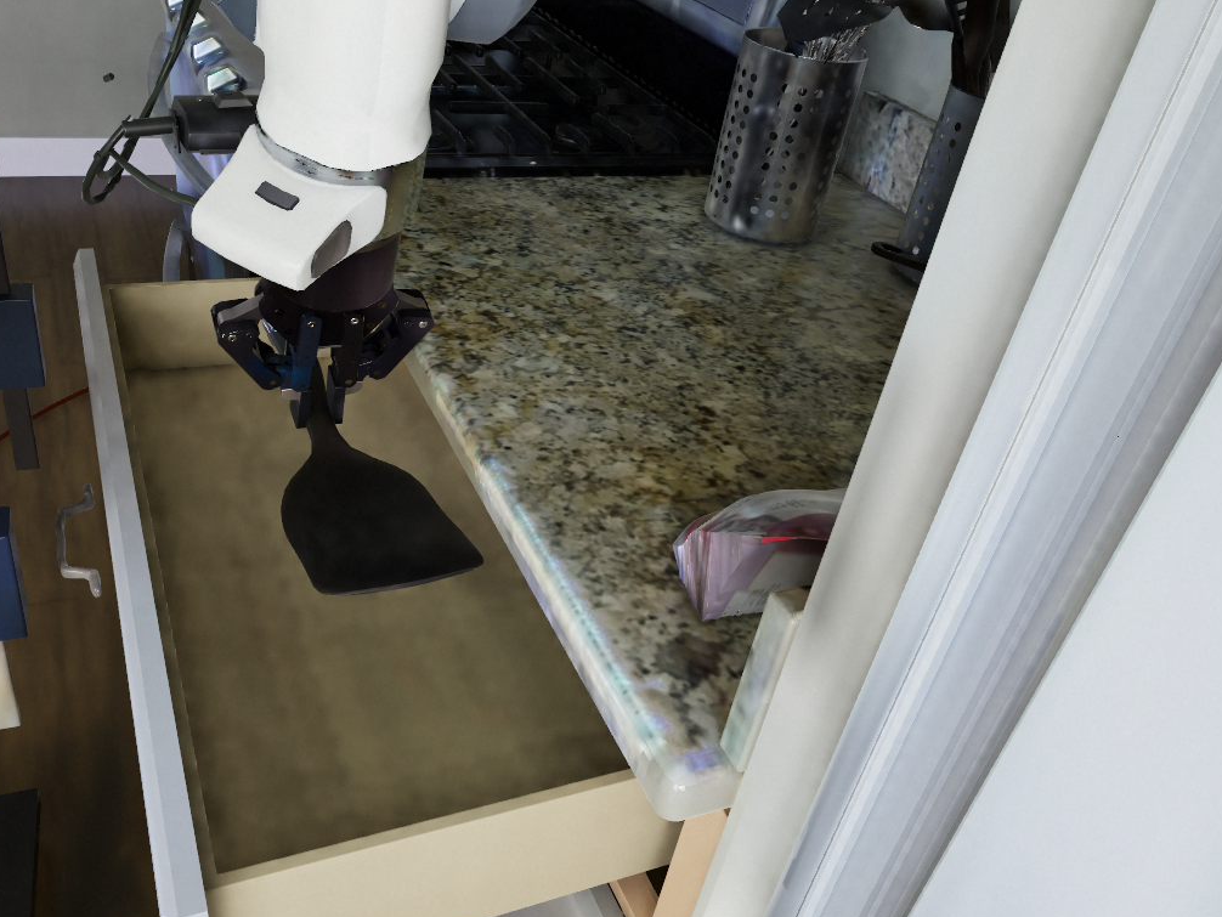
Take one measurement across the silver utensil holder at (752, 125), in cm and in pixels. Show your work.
True span ≈ 17.7 cm
Edge pixels: (760, 240), (803, 56)
Span in the image = √((803 - 760)² + (240 - 56)²) = 189 px
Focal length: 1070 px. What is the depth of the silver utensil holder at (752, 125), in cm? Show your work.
Distance = focal length · true span / span in the image = 1070 · 17.7 / 189 = 100.2 cm
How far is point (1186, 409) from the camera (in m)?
0.28
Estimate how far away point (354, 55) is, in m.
0.47
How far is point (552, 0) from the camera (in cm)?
166.7
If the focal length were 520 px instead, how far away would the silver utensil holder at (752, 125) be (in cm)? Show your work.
Distance = focal length · true span / span in the image = 520 · 17.7 / 189 = 48.7 cm
